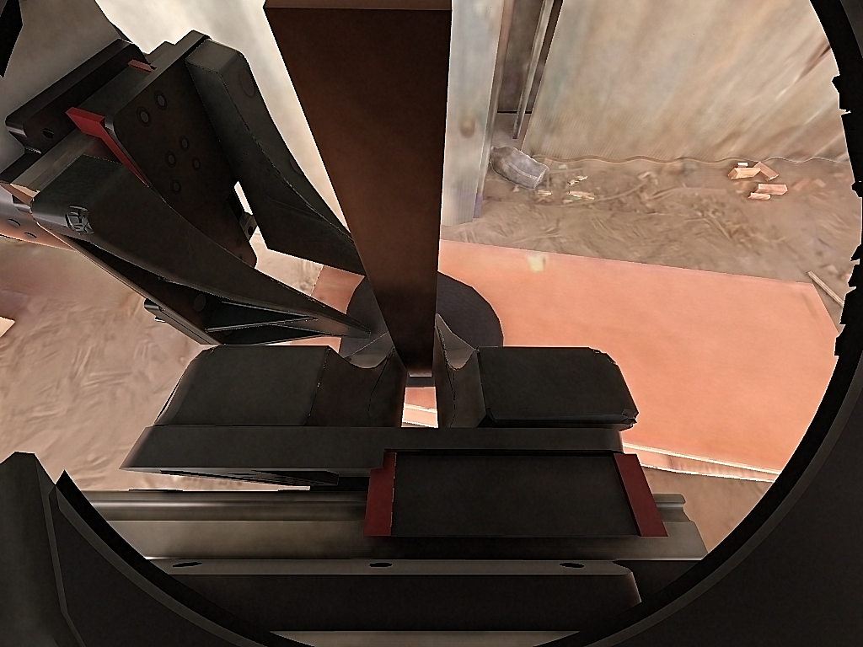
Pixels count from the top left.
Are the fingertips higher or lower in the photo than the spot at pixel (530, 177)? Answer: lower
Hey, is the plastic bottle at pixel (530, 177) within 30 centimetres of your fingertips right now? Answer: nope
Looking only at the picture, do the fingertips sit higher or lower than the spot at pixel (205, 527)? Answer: higher
